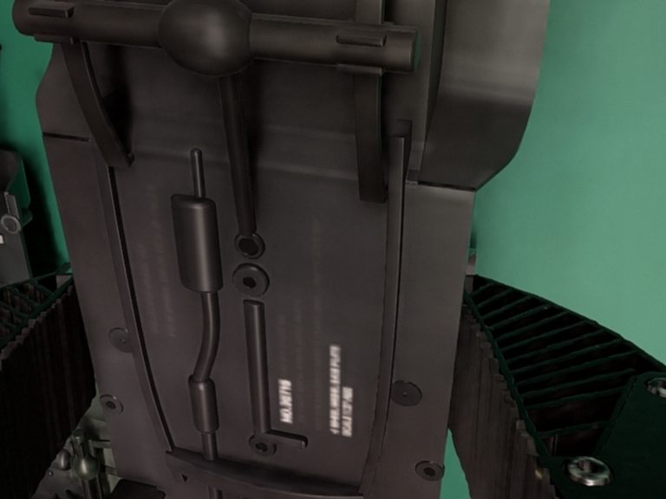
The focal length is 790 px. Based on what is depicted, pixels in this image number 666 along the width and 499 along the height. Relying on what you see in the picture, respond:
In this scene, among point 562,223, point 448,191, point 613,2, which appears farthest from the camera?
point 562,223

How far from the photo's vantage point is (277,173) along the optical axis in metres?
0.116

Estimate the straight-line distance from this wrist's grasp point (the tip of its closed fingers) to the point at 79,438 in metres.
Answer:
0.149

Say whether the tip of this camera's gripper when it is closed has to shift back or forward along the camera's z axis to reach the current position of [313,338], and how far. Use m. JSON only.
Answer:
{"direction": "back", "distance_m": 0.025}

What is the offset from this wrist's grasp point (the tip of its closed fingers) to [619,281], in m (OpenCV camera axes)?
(0.095, -0.006, 0.069)

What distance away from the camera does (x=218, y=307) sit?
0.435 feet

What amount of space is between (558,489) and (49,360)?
0.086m

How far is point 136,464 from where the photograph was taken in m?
0.164

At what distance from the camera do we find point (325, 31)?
0.091 m

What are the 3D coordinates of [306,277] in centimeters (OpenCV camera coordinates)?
(-0.4, 0.4, 12.5)

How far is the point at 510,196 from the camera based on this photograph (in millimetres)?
220

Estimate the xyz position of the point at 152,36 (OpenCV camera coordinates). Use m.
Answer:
(-0.022, -0.026, 0.096)

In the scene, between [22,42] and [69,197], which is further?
[22,42]

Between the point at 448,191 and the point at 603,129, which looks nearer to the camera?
the point at 448,191

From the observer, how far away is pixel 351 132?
114 mm

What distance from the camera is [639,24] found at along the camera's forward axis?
18.8cm

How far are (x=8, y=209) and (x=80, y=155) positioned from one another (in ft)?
0.431

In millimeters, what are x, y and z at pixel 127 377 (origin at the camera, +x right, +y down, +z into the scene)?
(-39, 24, 149)

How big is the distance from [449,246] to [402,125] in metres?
0.019

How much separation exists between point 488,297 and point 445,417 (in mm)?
23

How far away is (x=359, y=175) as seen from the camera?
0.107m

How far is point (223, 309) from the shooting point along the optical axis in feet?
0.437

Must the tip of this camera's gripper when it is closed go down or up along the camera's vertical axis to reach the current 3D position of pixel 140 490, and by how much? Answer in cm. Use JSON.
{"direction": "down", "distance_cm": 3.6}

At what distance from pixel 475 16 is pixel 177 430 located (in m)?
0.095

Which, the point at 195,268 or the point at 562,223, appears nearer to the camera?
the point at 195,268

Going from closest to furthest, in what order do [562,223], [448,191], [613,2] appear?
[448,191], [613,2], [562,223]

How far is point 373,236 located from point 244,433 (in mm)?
54
